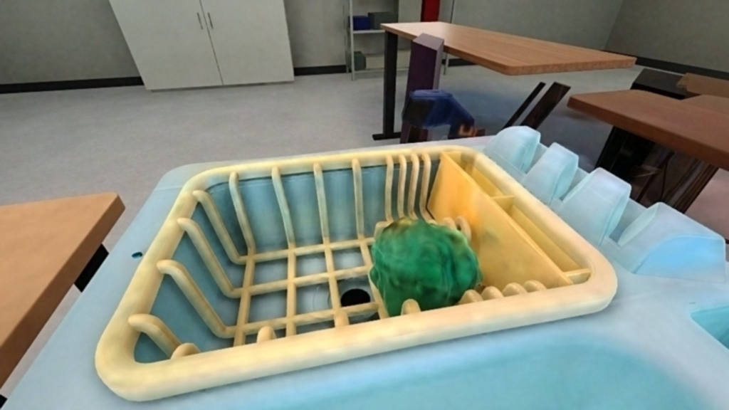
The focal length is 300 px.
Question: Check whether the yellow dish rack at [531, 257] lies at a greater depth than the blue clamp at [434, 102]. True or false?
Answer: false

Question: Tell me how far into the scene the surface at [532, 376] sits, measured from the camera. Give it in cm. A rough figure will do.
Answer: 11

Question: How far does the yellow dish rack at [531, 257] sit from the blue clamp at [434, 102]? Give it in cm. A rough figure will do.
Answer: 28

